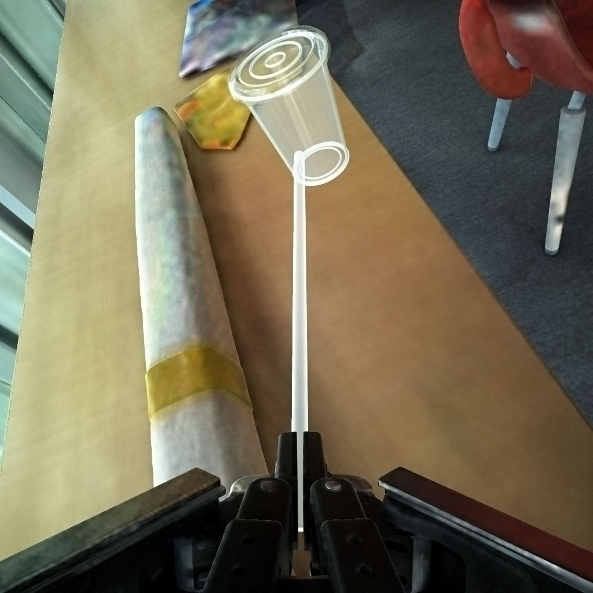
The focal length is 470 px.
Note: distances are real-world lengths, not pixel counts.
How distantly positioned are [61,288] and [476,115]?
1.356 metres

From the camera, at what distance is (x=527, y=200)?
1.228 metres

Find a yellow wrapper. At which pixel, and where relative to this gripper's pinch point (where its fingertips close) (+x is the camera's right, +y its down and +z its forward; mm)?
[199,110], offset (-135, -313, 481)

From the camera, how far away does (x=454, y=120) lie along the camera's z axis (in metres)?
1.497

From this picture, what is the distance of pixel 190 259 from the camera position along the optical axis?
0.430 meters

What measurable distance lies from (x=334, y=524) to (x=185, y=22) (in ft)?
3.247

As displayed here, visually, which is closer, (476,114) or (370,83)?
(476,114)

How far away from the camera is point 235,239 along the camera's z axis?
491 millimetres

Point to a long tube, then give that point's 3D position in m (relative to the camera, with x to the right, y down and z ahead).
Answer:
(207, 428), at (-0.058, 0.085, 0.306)

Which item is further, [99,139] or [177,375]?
[99,139]

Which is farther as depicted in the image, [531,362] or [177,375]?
[177,375]

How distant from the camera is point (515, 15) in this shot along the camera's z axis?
753 millimetres

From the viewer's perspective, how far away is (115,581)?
0.098 metres

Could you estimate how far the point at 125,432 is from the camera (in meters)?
0.406

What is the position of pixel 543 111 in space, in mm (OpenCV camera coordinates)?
(719, -539, 1377)

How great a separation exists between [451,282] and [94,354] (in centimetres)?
34.7

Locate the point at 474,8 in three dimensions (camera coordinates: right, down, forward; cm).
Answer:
(26.7, -43.0, 70.8)

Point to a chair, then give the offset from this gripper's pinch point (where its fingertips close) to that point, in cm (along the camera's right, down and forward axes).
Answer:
(540, 52), offset (40.9, -46.8, 62.7)

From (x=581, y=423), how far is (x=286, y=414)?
194mm

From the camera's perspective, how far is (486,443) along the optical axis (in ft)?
0.969
